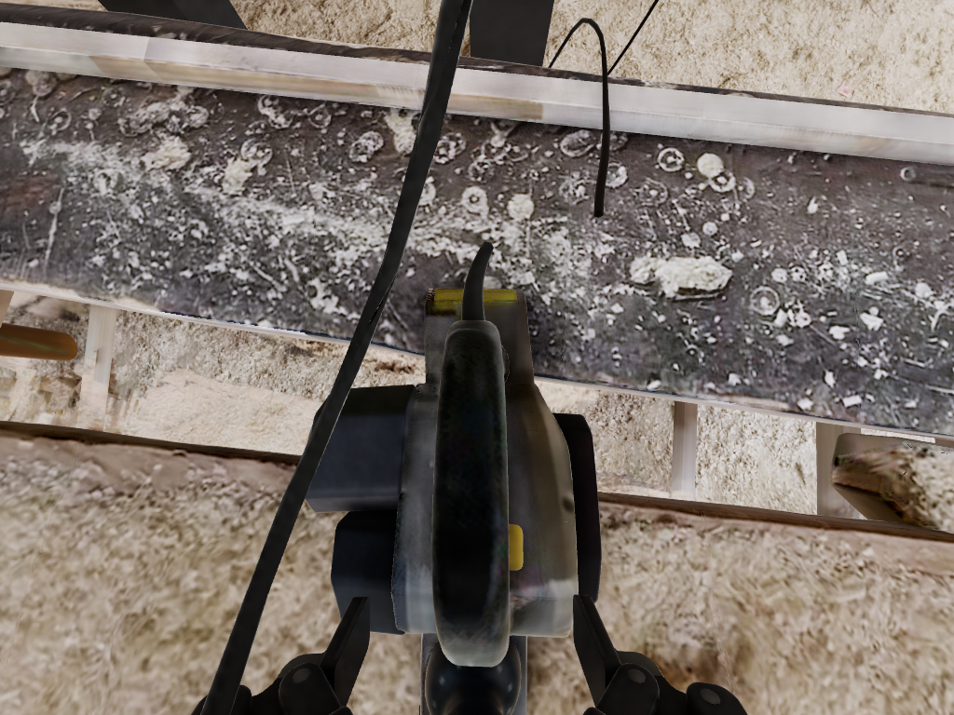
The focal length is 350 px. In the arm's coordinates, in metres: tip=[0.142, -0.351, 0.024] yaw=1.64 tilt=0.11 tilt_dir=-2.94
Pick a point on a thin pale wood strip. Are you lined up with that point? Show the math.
Thin pale wood strip: pixel (306, 81)
Spot straight below the gripper: (472, 583)
Error right in the picture: about -0.146 m
Error up in the picture: about 0.365 m
Picture right, in the arm's axes = (cos(yaw), sin(yaw)) = (cos(1.64), sin(1.64)) = (-0.069, 0.998)
Picture up, in the arm's axes = (-sin(yaw), cos(yaw)) = (-0.998, -0.069)
Move = error right * picture right + error up * picture up = -0.146 * (-0.069, 0.998) + 0.365 * (-0.998, -0.069) = (-0.354, -0.171) m
New position = tip + move = (0.142, -0.351) + (-0.354, -0.171) = (-0.212, -0.522) m
Length of the move = sqrt((-0.354)^2 + (-0.171)^2) = 0.393 m
Lined up (within 0.02 m)? 0.393 >= 0.02, so no
